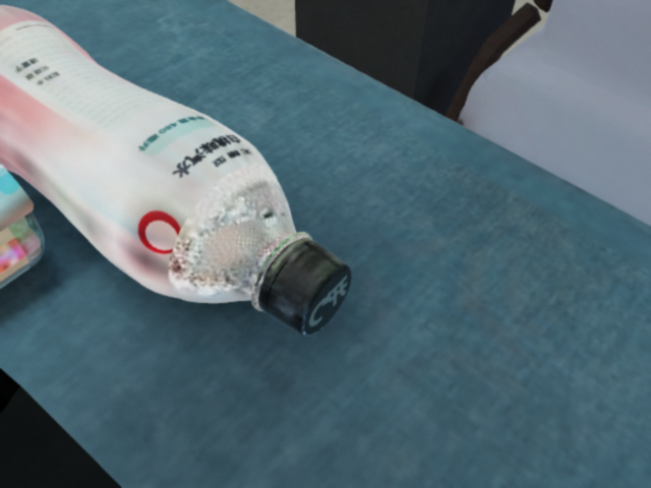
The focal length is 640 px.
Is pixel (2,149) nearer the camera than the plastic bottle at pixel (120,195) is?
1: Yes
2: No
2
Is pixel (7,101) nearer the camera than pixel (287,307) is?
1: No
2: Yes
1
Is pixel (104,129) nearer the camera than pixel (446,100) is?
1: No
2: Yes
2
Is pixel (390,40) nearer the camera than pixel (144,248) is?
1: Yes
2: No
2
